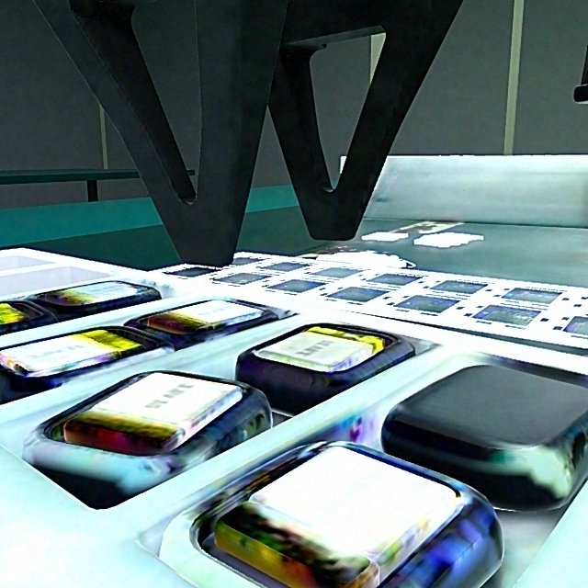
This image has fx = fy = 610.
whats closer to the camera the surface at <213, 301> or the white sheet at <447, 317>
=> The surface at <213, 301>
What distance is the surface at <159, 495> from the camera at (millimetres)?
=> 103 millimetres
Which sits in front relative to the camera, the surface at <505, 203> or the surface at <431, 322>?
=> The surface at <431, 322>
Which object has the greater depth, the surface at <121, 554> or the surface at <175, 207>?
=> The surface at <175, 207>
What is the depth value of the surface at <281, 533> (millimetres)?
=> 89 millimetres
